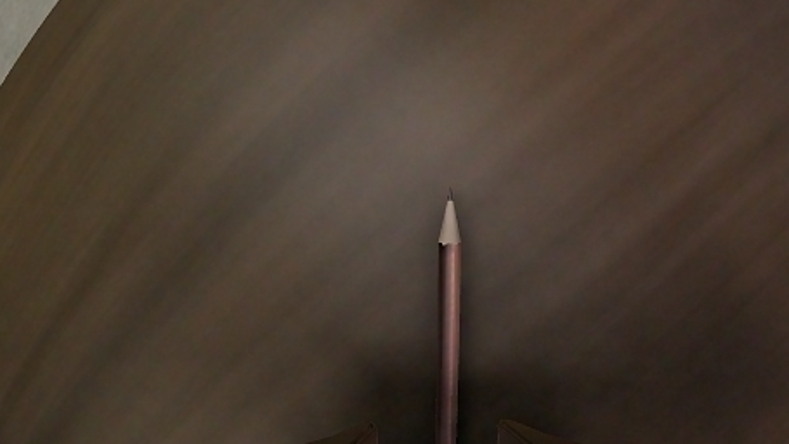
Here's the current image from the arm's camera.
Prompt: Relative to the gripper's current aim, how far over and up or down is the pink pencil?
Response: Just 0.4 cm to the right and 2.5 cm up.

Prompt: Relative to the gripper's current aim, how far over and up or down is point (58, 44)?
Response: Just 15.9 cm to the left and 15.4 cm up.

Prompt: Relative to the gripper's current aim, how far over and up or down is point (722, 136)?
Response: Just 10.4 cm to the right and 11.0 cm up.

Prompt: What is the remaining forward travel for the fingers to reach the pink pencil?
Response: 0.7 cm along the approach axis.

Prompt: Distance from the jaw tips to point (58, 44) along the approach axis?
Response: Something like 1.7 cm.

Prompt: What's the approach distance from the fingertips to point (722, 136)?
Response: Point (722, 136) is 1.2 cm ahead.

